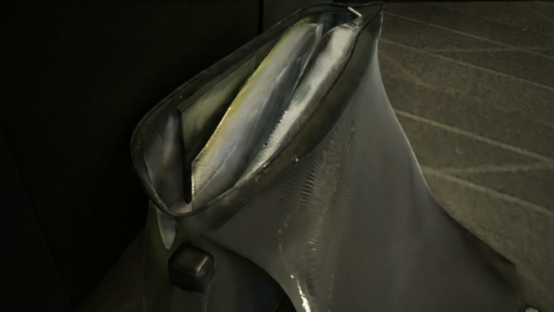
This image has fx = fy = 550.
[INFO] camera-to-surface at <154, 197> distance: 44.3cm
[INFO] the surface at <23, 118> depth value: 37.2cm
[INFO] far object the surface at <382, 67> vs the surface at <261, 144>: The surface at <382, 67>
